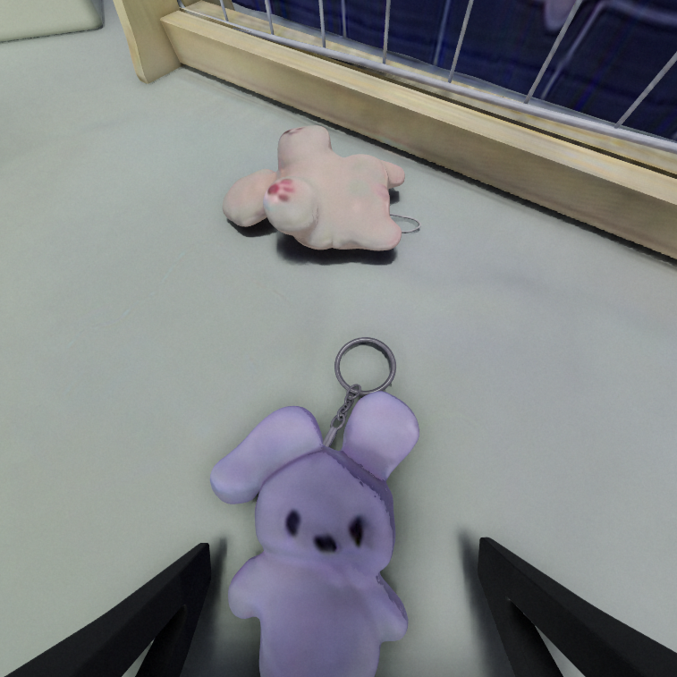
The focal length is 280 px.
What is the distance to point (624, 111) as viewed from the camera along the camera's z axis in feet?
0.761

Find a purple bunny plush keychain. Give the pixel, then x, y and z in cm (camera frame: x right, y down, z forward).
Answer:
(311, 534), at (-0.8, 6.0, 8.4)

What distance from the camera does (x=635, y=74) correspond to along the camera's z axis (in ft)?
0.697

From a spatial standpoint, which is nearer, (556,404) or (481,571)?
(481,571)

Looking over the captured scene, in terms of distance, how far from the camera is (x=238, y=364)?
0.138m

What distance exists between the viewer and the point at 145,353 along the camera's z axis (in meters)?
0.140

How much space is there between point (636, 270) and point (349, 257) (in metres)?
0.171

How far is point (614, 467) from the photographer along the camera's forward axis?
12.0 cm

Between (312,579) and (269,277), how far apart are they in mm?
137

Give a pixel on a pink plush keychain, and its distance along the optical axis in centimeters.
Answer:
[342, 187], 14.9 centimeters

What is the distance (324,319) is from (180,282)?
0.283 feet

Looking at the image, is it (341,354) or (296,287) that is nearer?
(341,354)

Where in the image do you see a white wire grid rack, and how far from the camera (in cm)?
(397,112), 18.7 cm

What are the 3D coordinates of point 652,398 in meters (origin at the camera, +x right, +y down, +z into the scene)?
(0.150, 0.029, 0.134)

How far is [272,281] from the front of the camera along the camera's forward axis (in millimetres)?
160

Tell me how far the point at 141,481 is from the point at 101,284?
11.2cm

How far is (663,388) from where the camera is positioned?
0.136m

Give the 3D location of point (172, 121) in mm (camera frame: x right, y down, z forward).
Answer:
(-136, -177, 226)

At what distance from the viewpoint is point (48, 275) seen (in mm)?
159
